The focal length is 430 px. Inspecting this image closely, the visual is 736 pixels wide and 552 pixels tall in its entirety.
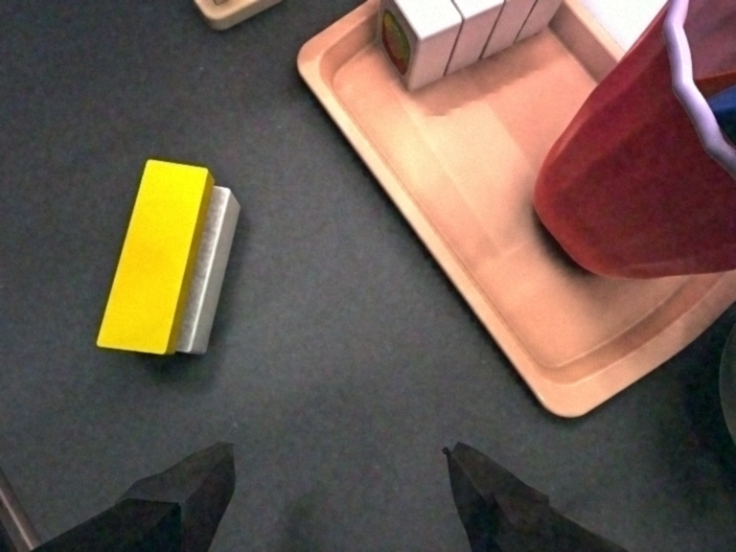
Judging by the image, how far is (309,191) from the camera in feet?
0.683

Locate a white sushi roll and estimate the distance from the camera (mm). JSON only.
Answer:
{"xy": [544, 8], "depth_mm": 211}

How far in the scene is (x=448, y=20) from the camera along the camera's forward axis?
0.603 ft

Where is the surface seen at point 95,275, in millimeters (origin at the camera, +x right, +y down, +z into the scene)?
(-123, 0, 193)

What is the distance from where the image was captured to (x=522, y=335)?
0.198m

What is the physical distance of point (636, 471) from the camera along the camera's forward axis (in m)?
0.191

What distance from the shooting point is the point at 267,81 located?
21.9 cm

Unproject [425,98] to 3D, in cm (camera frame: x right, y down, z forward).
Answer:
(3.0, -9.1, 22.0)

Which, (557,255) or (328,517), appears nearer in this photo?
(328,517)

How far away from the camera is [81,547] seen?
0.259 ft

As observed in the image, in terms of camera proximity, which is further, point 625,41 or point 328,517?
point 625,41

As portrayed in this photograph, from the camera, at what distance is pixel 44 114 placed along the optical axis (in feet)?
0.680

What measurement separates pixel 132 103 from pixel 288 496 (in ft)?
0.652

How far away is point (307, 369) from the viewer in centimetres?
19.1

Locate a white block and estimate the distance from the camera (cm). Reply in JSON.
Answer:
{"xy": [466, 46], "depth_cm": 20.5}

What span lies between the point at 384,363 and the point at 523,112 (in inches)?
5.78

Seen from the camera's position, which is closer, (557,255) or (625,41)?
(557,255)

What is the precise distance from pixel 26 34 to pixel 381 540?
29.4cm

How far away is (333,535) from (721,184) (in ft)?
0.591
